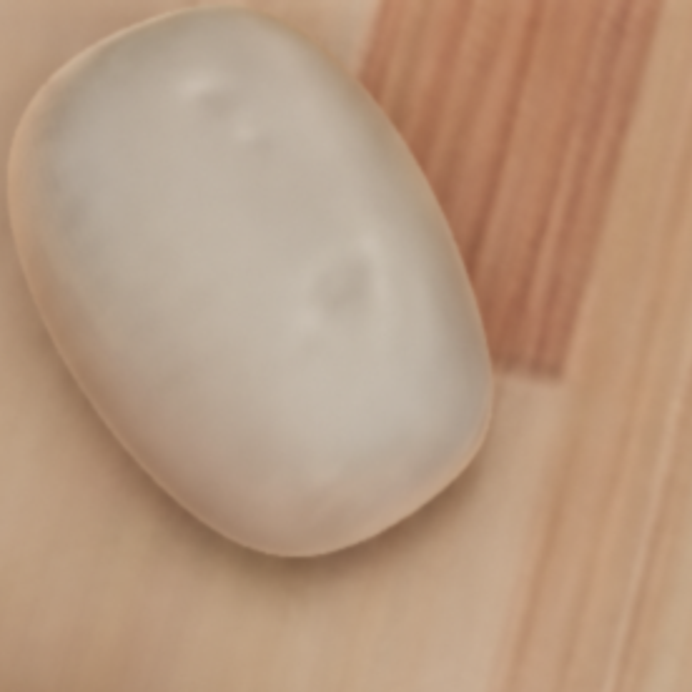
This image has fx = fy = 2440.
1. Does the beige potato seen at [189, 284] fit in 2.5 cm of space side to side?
No.
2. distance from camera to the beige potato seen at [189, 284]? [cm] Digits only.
22
